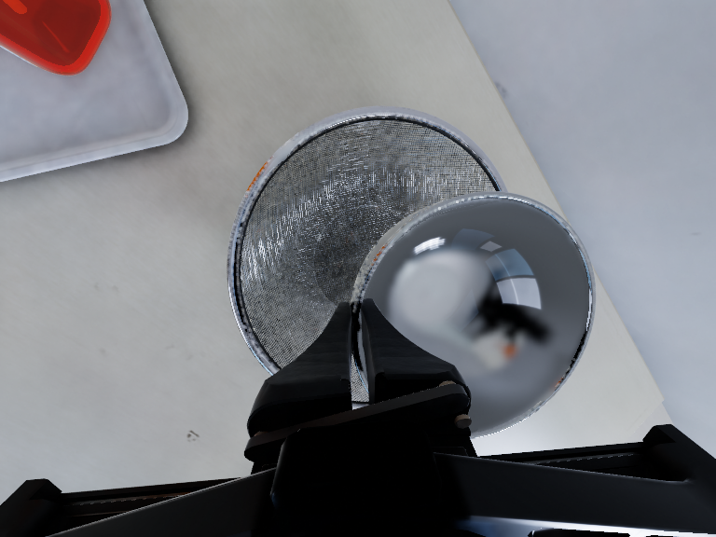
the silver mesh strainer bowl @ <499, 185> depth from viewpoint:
0.170 metres
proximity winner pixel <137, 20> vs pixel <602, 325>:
pixel <137, 20>
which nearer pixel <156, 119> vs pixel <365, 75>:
pixel <156, 119>
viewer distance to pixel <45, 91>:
0.162 metres
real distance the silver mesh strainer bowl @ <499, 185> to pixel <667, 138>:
0.138 metres
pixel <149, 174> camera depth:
0.185 metres
